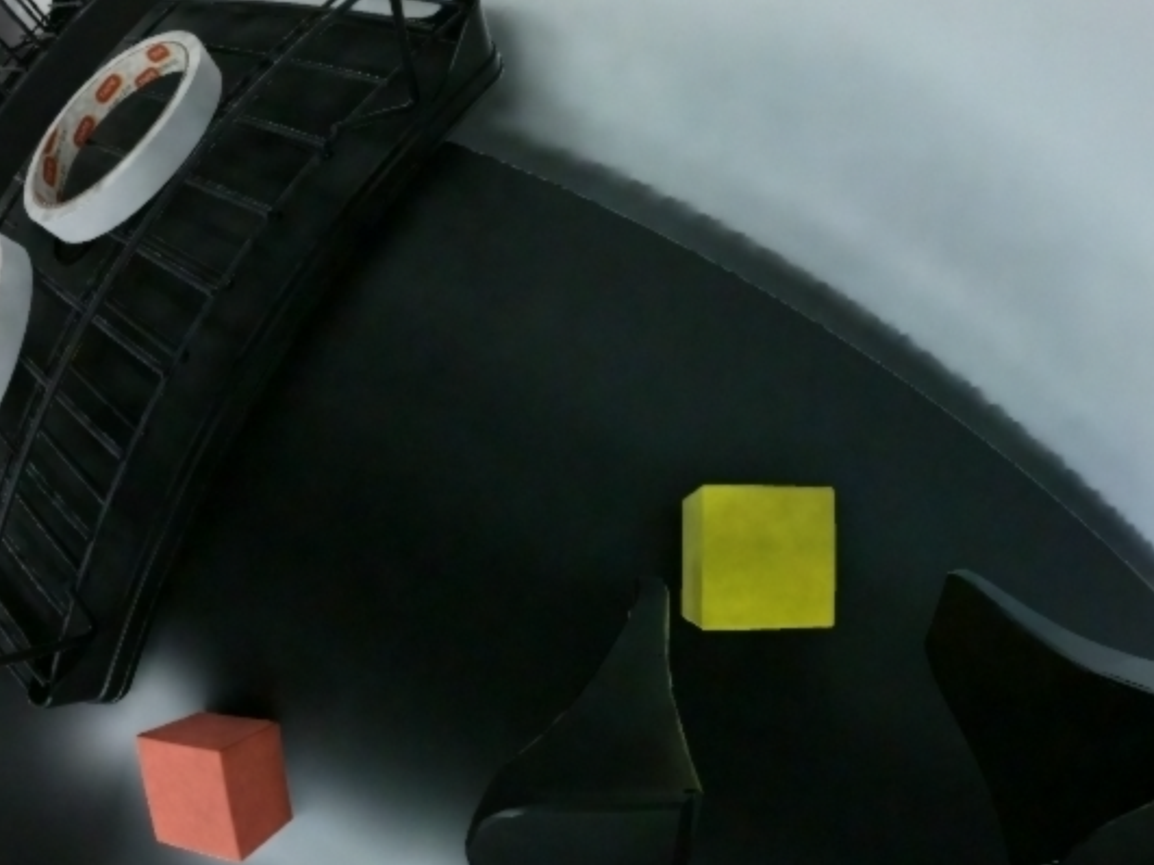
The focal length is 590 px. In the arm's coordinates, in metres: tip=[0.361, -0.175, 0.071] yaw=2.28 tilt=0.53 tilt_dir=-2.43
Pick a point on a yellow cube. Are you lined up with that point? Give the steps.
Yellow cube: pixel (735, 548)
Where the gripper would land: (783, 605)
Offset right in the image ≈ -0.012 m
Offset up in the image ≈ 0.014 m
Image right, in the arm's axes = (cos(yaw), sin(yaw)) = (cos(2.28), sin(2.28)) = (-0.651, 0.759)
Image up, in the arm's axes = (-sin(yaw), cos(yaw)) = (-0.759, -0.651)
Move = offset right * image right + offset up * image up = -0.012 * (-0.651, 0.759) + 0.014 * (-0.759, -0.651) = (-0.003, -0.018) m
Target = tip + move = (0.361, -0.175) + (-0.003, -0.018) = (0.358, -0.193) m
Length of the move = sqrt((-0.003)^2 + (-0.018)^2) = 0.018 m
Lined up (within 0.02 m)? 0.018 < 0.02, so yes
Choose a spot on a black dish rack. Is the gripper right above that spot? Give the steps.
Black dish rack: pixel (272, 227)
Where the gripper would land: (783, 605)
Offset right in the image ≈ -0.160 m
Offset up in the image ≈ 0.123 m
Image right, in the arm's axes = (cos(yaw), sin(yaw)) = (cos(2.28), sin(2.28)) = (-0.651, 0.759)
Image up, in the arm's axes = (-sin(yaw), cos(yaw)) = (-0.759, -0.651)
Move = offset right * image right + offset up * image up = -0.160 * (-0.651, 0.759) + 0.123 * (-0.759, -0.651) = (0.011, -0.202) m
Target = tip + move = (0.361, -0.175) + (0.011, -0.202) = (0.372, -0.377) m
Length of the move = sqrt(0.011^2 + (-0.202)^2) = 0.202 m
Lined up (within 0.02 m)? 0.202 >= 0.02, so no
